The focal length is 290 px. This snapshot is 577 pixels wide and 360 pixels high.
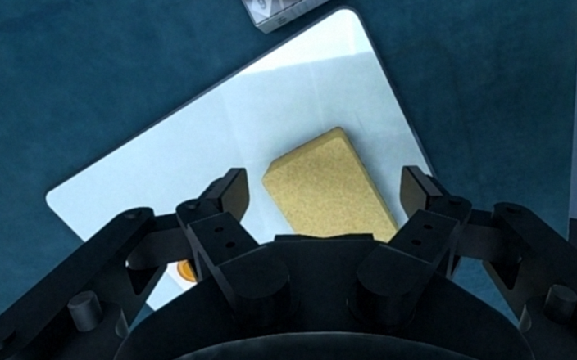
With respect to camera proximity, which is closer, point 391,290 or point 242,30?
point 391,290

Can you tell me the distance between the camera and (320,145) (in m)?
0.19

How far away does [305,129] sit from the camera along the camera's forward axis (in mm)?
219

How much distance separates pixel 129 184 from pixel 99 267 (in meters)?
0.19

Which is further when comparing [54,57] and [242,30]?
[54,57]

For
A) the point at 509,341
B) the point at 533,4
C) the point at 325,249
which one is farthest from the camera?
the point at 533,4

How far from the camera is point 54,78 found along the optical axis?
238mm

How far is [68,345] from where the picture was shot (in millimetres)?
72

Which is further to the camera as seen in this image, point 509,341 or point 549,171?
point 549,171

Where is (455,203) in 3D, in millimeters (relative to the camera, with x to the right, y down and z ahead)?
(61, 8, 95)

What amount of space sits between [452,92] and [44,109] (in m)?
0.31

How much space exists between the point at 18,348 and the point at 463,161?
0.25 metres

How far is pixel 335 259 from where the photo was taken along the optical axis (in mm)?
78

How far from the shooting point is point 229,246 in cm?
8.0

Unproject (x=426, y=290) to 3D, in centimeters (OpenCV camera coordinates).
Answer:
(3.3, 2.6, 6.4)

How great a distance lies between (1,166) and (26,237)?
2.76 inches

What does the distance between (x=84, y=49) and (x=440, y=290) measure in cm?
27.0

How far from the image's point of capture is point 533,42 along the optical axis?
17.5 cm

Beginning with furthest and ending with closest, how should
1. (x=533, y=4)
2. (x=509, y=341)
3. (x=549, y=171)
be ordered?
1. (x=549, y=171)
2. (x=533, y=4)
3. (x=509, y=341)

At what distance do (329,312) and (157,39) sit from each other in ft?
0.73

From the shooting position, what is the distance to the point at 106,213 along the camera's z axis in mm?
274

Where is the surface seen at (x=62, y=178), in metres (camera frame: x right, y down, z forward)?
(-0.181, -0.002, 0.267)

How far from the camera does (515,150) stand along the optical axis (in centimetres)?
20.6
